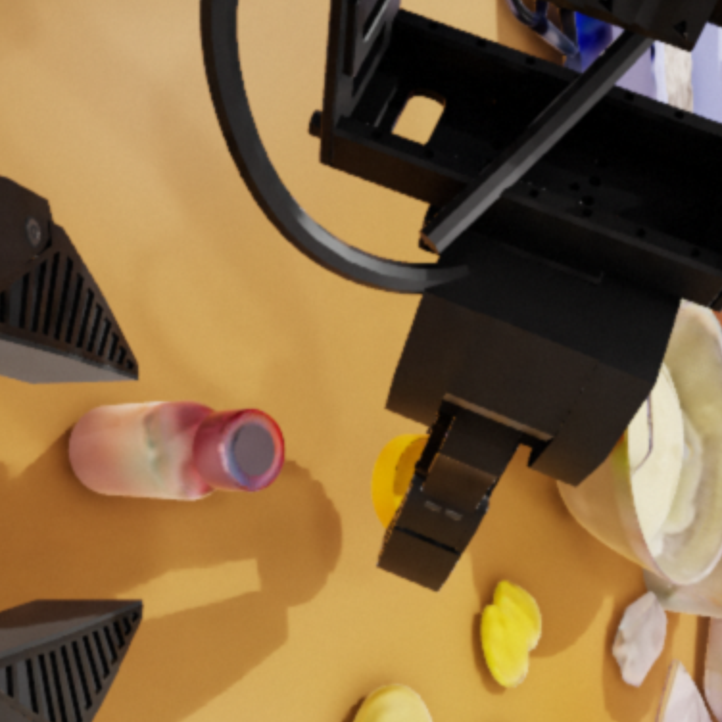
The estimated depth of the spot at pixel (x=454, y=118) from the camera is 21.0 cm.
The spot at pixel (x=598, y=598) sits 55.7 cm from the camera.
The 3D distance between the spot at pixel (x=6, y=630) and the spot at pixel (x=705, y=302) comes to 16.1 cm.
